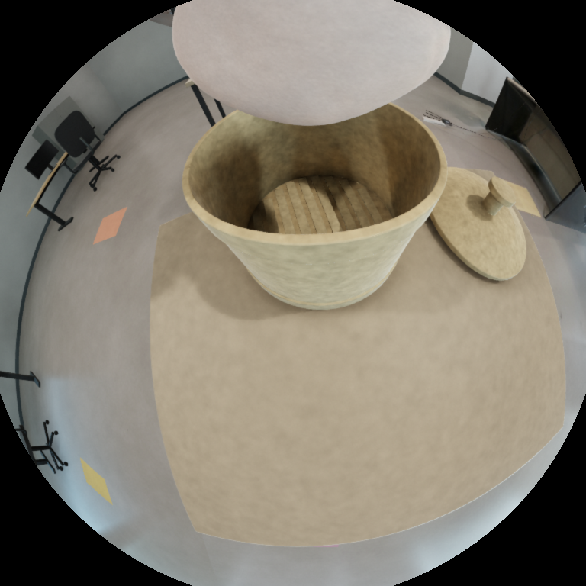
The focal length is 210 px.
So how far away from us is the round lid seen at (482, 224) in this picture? 0.13 metres
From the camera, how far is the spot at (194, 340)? 0.16 metres
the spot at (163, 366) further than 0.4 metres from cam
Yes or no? no
